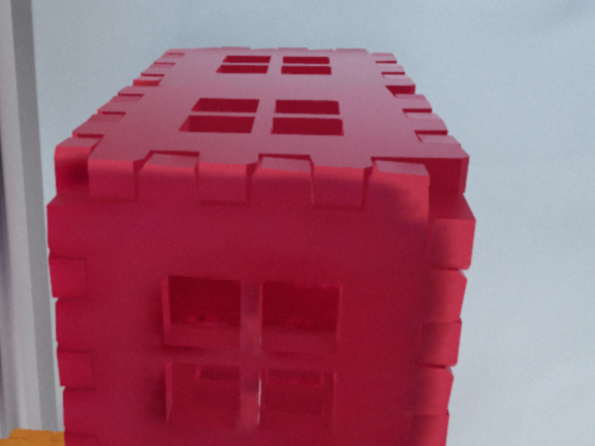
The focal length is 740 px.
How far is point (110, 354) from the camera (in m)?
0.101
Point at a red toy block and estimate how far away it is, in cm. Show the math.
Location: (344, 203)
Endpoints: (47, 246), (472, 246)
Size in the image = 472 - 47 = 425 px
Real size ≈ 5.3 cm
Depth = focal length × real size / size in the image = 740 × 5.3 / 425 = 9.2 cm
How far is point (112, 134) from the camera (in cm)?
10.2
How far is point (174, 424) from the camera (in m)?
0.104
